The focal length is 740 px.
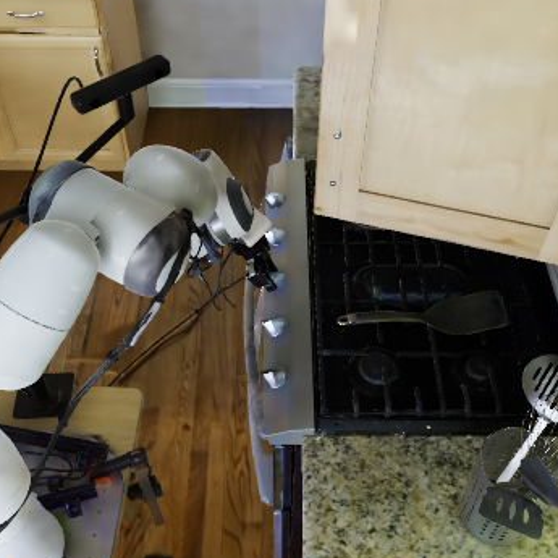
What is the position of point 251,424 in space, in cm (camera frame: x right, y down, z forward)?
(-6.6, 35.1, 177.7)

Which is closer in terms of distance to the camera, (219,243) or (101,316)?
(219,243)

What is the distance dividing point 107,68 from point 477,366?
1.89 metres

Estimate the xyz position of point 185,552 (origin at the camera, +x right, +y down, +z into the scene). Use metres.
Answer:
(-0.270, 0.789, 2.121)

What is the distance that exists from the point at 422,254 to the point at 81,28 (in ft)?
5.38

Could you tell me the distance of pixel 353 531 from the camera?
1.23 meters

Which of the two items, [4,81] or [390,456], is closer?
[390,456]

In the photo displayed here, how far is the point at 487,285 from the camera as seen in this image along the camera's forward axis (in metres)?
1.62

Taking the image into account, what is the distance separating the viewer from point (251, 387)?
149.9 cm

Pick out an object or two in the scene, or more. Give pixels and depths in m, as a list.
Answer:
- stove grate (405, 303): 1.524 m
- slotted turner (536, 510): 1.037 m

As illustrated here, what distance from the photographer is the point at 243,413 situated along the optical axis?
95.59 inches

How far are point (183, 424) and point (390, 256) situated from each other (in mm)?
1057

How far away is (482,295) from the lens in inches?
59.72

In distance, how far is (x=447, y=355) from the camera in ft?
4.72

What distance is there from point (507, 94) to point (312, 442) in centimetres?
75.3

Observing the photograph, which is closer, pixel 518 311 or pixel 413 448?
pixel 413 448

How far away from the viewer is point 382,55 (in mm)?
809

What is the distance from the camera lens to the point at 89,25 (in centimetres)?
260.4
